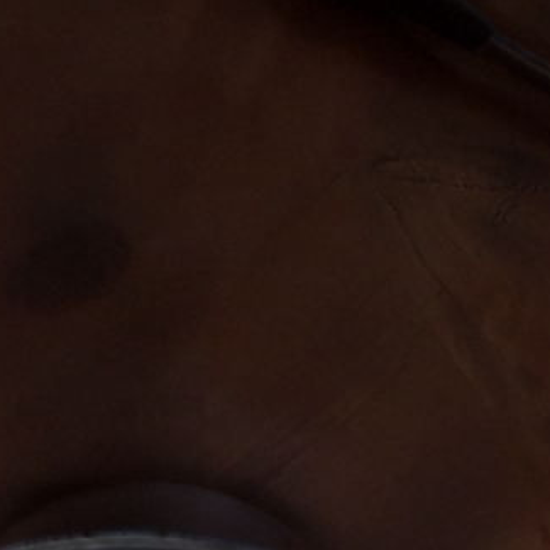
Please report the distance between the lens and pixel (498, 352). roughly 20.3 cm
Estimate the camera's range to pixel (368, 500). roughly 19.3 cm
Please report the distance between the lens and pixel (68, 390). roughly 18.0 cm
